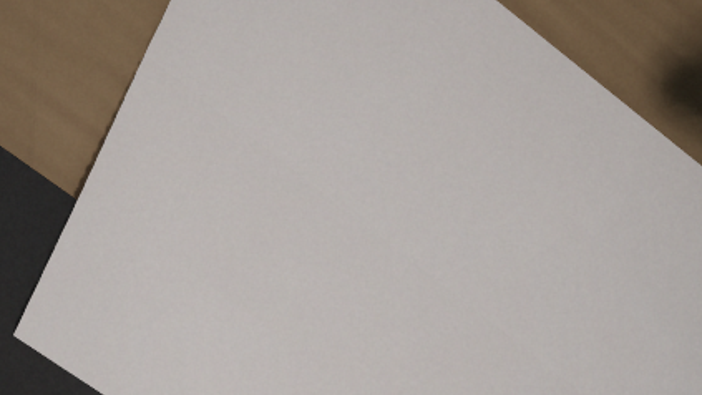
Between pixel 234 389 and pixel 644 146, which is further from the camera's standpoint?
pixel 644 146

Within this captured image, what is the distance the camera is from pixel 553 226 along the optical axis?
3.384 ft

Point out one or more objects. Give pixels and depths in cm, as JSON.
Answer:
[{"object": "white paper sheet", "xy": [452, 259], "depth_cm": 100.4}]

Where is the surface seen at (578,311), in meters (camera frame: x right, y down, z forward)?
(0.086, 0.043, 1.036)

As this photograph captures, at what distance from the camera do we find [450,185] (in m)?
1.005

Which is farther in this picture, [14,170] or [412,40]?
[412,40]

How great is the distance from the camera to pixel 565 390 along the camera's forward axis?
1.030 m

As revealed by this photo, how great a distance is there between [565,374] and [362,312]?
9.6 centimetres

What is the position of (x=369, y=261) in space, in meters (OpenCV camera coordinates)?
(0.007, 0.023, 0.982)

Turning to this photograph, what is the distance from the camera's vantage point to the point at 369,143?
38.79 inches

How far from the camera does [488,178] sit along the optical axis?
39.98 inches

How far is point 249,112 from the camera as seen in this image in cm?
95.7

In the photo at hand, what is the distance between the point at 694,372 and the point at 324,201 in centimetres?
18.3

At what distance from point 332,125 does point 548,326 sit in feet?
0.394

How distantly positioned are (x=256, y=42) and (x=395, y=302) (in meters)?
0.108

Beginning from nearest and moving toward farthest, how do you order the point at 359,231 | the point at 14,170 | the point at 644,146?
the point at 14,170 < the point at 359,231 < the point at 644,146

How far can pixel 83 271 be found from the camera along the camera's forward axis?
913 mm

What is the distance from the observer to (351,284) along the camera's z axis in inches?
38.43
